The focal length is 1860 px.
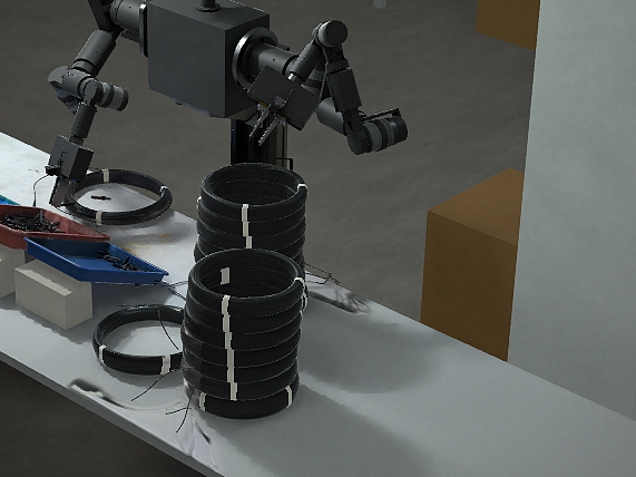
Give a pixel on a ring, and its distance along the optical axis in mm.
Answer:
(281, 385), 4096 mm

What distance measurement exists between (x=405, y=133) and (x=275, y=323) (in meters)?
0.760

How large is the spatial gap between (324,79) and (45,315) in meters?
0.919

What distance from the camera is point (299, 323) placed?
408.5 cm

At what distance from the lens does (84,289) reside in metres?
4.425

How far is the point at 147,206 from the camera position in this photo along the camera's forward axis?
16.143ft

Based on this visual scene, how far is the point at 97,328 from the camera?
4.353m

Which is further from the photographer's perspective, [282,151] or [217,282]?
[282,151]

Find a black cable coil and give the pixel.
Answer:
(124, 174)

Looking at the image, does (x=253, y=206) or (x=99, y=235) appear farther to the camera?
(x=99, y=235)

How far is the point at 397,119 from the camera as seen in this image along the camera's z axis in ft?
14.905

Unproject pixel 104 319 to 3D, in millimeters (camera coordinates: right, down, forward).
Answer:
(-505, 191, 4394)

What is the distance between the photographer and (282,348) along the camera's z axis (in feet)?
13.306

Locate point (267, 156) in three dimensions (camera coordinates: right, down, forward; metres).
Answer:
(-0.141, -0.230, 5.221)

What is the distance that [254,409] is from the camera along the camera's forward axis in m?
4.087

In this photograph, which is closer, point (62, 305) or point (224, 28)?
point (62, 305)

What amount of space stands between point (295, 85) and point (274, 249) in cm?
41.5

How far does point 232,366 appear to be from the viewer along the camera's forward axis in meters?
4.033

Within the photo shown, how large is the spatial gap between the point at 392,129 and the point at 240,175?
387 mm
